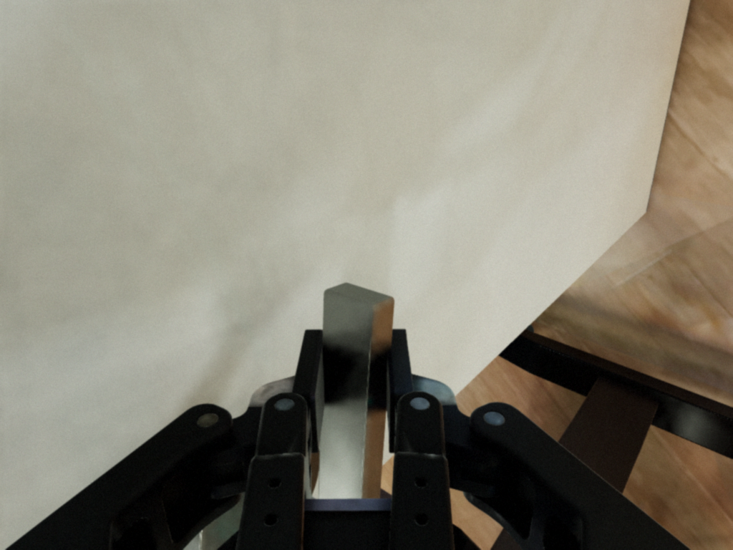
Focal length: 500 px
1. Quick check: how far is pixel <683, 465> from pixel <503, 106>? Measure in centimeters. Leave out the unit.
102.2
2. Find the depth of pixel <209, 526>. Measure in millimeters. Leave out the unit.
189
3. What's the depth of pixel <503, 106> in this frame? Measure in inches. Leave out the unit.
13.2
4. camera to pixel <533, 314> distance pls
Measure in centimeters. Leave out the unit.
49.6
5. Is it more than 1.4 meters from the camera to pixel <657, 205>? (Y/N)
N.
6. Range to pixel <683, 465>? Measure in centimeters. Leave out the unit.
102.5
